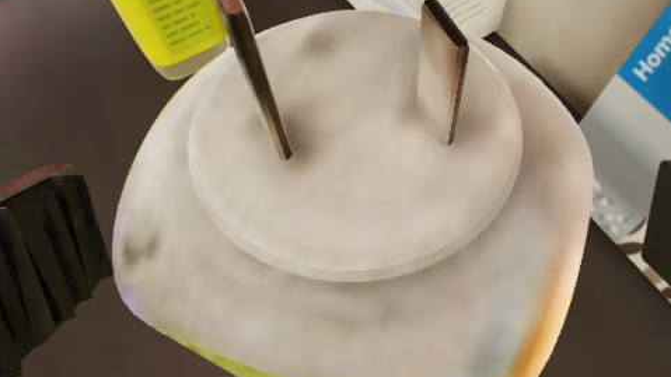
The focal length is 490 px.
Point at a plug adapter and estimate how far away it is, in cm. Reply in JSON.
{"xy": [369, 157], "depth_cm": 5.0}
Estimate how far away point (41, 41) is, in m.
0.34
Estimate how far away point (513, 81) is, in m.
0.06
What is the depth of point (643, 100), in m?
0.24
